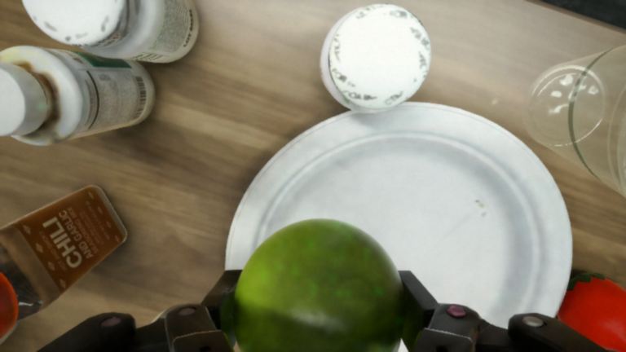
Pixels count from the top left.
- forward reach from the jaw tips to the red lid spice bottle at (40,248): 2.9 centimetres.
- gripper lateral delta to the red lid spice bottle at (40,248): Left 13.7 centimetres.
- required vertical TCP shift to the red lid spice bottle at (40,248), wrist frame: Up 0.9 centimetres.
